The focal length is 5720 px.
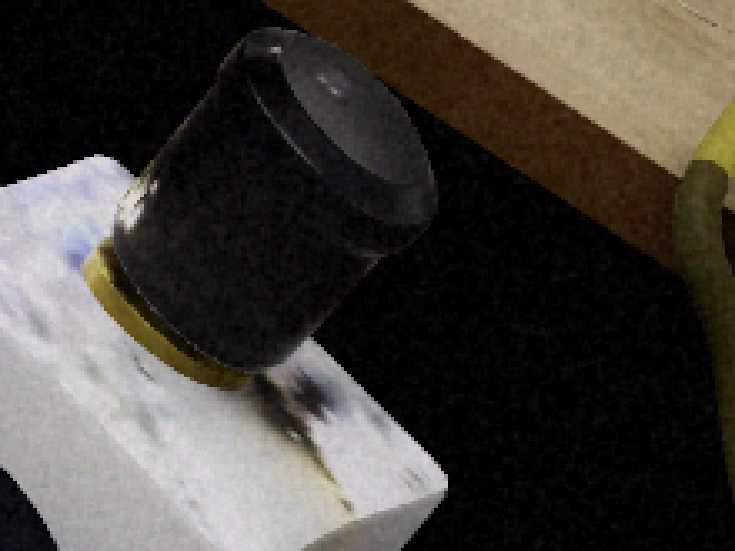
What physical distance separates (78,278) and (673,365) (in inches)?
51.05

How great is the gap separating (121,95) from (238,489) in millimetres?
1382

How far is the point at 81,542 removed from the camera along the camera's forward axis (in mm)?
804

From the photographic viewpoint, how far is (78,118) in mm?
2199

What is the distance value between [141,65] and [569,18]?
3.376 feet

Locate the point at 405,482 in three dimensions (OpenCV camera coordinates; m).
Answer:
(0.006, 0.031, 0.848)

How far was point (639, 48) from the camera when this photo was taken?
1159mm

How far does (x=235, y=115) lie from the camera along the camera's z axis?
0.811m

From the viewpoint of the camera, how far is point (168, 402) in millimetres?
817

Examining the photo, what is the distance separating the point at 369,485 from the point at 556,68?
0.311 meters

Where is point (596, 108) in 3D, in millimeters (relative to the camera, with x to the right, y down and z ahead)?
(45, -33, 1132)

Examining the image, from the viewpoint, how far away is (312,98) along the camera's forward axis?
81.2cm

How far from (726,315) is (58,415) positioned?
0.325 meters

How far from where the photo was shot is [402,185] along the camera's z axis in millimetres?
815

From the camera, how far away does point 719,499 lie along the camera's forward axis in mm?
2126

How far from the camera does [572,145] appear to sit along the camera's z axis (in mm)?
1131

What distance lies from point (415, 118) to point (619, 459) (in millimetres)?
148

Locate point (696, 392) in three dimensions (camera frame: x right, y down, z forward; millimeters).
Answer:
(121, 43, 2116)
